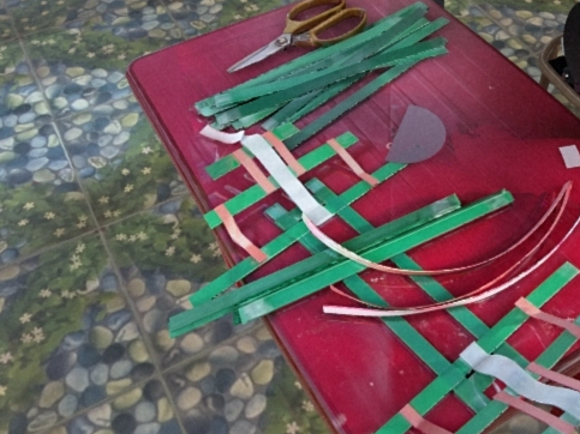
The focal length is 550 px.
Q1. Tell me: the white curved strip at (329, 311) or the flat semicircle at (423, 137), which is nearer the camera? Use a full sentence.
A1. Of the white curved strip at (329, 311) and the flat semicircle at (423, 137), the lower depth value goes to the white curved strip.

Q2. Could you estimate how far the point at (285, 221) is from the camera? Use a full sentence.
A2. The point at (285, 221) sits 57.6 centimetres from the camera.

Q3. I want the one farther from the camera, the point at (233, 158) or the point at (18, 22). Use a full sentence.
A3. Out of the point at (233, 158) and the point at (18, 22), the one further from the camera is the point at (18, 22).

